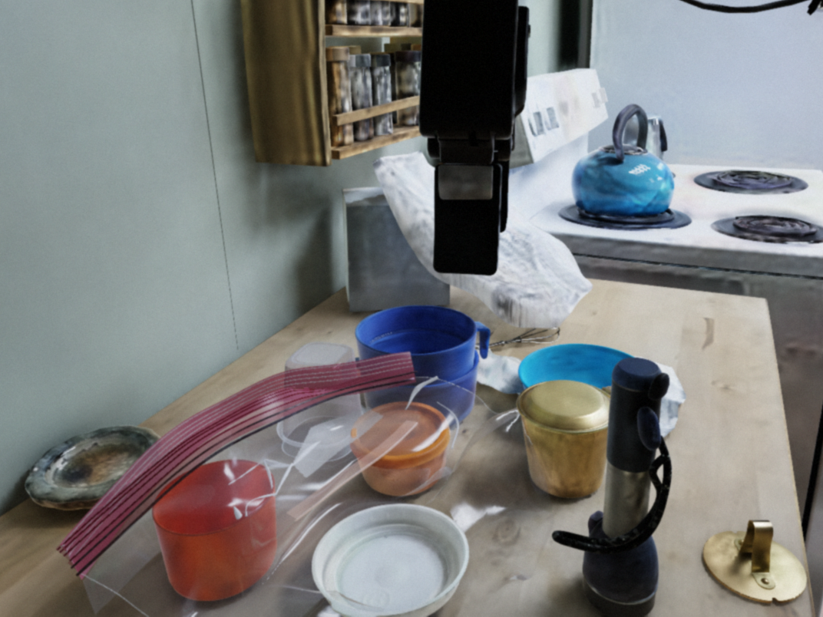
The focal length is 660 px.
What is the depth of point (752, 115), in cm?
185.4
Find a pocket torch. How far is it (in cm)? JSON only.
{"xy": [620, 588], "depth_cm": 37.4}
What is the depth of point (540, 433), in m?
0.468
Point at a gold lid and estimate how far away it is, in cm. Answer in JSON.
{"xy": [739, 572], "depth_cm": 41.0}
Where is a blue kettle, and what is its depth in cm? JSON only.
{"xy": [607, 191], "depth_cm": 119.1}
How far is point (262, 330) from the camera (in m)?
0.771
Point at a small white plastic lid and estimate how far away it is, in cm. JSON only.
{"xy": [424, 545], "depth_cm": 43.5}
